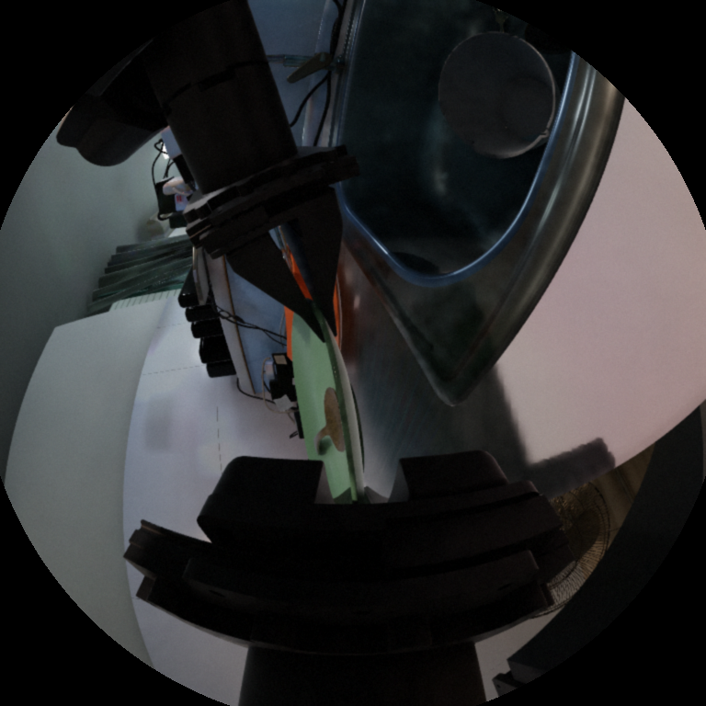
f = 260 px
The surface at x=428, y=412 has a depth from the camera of 20 centimeters.
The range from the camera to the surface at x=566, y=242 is 7 centimeters.
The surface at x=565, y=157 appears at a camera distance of 6 centimeters.
